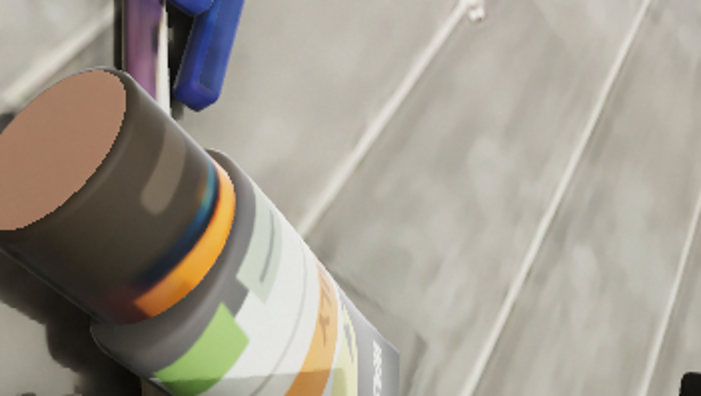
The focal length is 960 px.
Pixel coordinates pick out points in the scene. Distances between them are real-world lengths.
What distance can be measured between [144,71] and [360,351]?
0.237 ft

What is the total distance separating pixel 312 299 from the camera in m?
0.17

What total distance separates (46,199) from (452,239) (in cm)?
14.8

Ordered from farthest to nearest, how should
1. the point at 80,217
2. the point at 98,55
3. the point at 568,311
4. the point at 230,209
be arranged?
the point at 568,311 > the point at 98,55 > the point at 230,209 > the point at 80,217

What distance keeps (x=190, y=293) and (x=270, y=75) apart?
0.09 metres

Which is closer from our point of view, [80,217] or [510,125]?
[80,217]

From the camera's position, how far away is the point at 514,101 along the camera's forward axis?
0.30 metres

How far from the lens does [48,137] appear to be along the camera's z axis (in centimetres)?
14.4

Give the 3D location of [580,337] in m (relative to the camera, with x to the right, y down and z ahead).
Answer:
(0.069, 0.042, 0.294)

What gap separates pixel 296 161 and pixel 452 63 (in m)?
0.08

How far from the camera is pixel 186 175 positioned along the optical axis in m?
0.14

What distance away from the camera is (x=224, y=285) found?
14.9cm

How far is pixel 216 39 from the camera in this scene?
0.20 meters

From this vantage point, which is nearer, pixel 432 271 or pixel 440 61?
pixel 432 271

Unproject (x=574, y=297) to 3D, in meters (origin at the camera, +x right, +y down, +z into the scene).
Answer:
(0.068, 0.030, 0.298)

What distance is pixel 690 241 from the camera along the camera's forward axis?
36.2cm

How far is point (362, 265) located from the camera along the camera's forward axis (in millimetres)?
236

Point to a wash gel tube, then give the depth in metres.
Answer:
(278, 351), 0.162 metres
